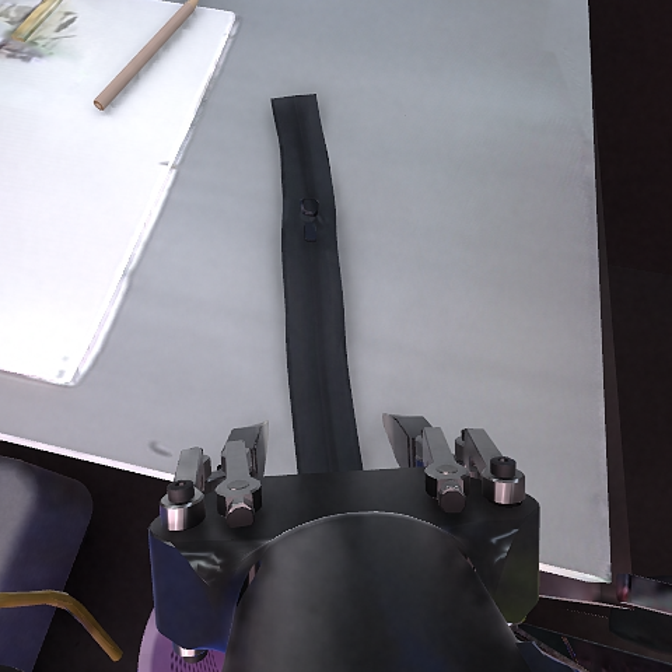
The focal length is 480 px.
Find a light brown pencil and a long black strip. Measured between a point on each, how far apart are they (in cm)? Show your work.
Light brown pencil: pixel (135, 69), depth ≈ 33.0 cm
Long black strip: pixel (303, 135), depth ≈ 31.4 cm
Offset in the image plane ≈ 12.8 cm
Depth offset = 33.0 - 31.4 = 1.6 cm
Total distance = sqrt(offset in the image plane^2 + depth offset^2) = sqrt(12.8^2 + 1.6^2) = 12.9 cm
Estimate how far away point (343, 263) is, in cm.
27.7
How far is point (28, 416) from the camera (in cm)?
23.3
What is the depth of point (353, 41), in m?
0.365
